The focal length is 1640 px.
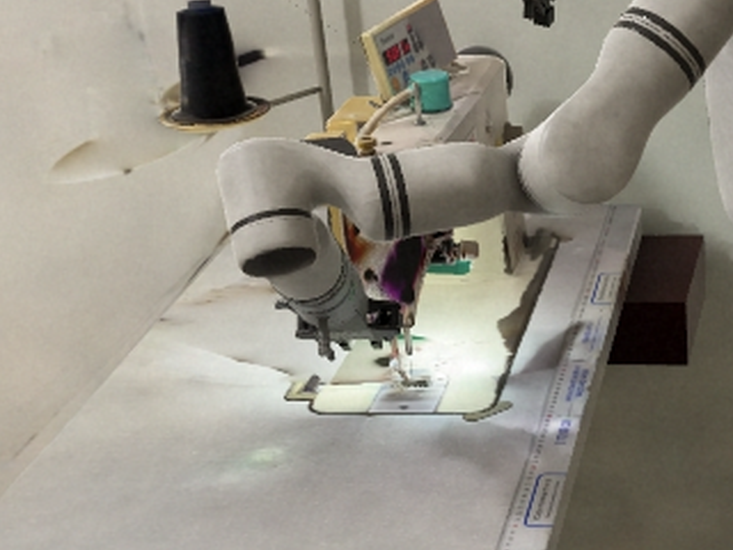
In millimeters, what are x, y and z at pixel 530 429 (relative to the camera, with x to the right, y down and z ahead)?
(146, 138, 1458)

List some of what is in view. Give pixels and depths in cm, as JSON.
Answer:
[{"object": "black thread cone", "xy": [200, 42], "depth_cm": 186.1}]

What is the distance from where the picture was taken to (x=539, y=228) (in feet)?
6.424

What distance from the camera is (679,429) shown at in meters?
2.096

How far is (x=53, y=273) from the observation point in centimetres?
228.2

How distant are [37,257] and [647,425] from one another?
0.852m

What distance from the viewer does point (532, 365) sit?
1.588 m

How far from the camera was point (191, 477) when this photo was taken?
144.7 centimetres

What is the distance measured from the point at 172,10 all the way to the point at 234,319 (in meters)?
0.488

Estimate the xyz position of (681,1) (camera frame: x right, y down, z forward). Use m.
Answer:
(0.215, -0.187, 1.123)

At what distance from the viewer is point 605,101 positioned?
1089 mm

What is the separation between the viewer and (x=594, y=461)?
7.051ft

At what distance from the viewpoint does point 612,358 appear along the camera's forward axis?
183.0cm

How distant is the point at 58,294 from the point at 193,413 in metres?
0.771
